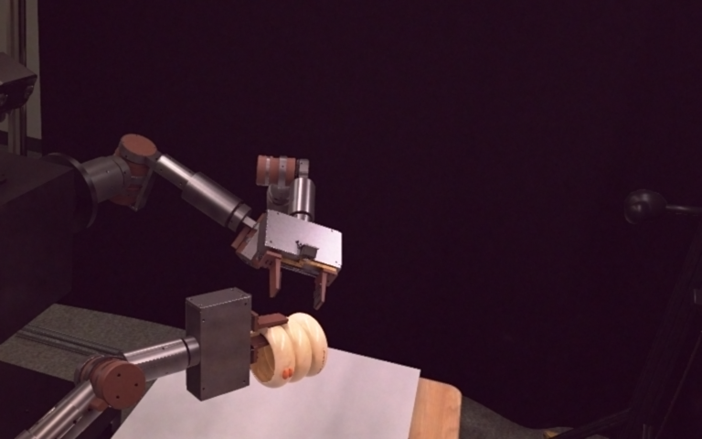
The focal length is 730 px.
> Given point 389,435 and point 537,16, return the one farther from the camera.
Point 537,16 is further away.
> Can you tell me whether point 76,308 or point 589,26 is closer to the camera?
That's point 589,26.
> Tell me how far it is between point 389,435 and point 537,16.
Approximately 4.1 feet.
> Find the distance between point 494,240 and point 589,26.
Around 2.4 feet, point to point.
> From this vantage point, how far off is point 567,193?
Roughly 7.1 feet from the viewpoint.
